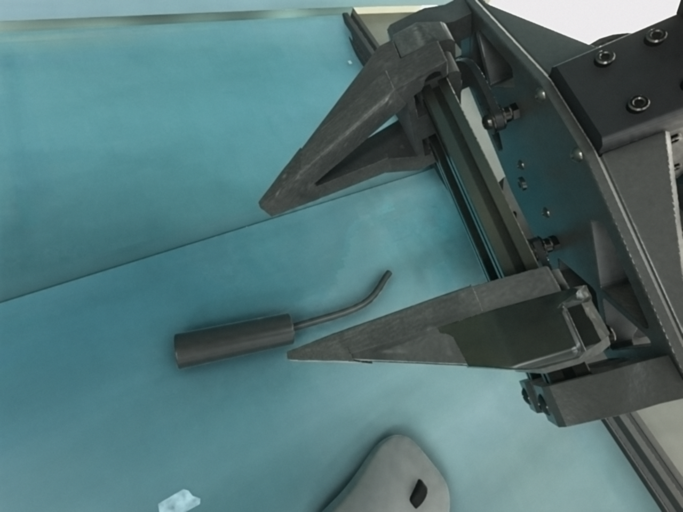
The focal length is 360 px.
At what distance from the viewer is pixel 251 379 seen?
23.6cm

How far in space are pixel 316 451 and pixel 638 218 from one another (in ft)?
0.70

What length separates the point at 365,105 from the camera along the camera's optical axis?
133 mm

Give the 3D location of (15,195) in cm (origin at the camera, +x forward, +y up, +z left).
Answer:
(24.4, 4.1, 22.3)

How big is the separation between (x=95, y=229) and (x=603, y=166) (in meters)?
0.29

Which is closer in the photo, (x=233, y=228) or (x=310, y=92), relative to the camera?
(x=233, y=228)

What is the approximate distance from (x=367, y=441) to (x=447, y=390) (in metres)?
0.07

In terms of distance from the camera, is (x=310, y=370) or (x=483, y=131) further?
(x=483, y=131)

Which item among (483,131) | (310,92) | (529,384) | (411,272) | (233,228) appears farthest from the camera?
(483,131)

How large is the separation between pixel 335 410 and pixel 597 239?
0.19 meters

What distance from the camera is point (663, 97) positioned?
0.09 m

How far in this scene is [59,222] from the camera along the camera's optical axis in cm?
24.5

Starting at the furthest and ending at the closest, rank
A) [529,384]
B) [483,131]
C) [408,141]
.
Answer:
[483,131], [408,141], [529,384]

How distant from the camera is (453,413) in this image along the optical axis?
0.27 meters

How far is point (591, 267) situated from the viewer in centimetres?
11.3

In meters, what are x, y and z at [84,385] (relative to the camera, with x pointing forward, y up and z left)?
(0.209, -0.076, 0.150)

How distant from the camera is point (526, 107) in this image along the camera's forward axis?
118mm

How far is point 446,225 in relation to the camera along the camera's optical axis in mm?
341

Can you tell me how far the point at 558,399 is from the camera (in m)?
0.09

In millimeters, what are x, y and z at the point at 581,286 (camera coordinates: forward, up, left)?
(91, -8, -61)

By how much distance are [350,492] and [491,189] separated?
0.19 meters

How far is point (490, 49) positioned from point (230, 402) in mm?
233

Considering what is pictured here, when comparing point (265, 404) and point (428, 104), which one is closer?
point (428, 104)
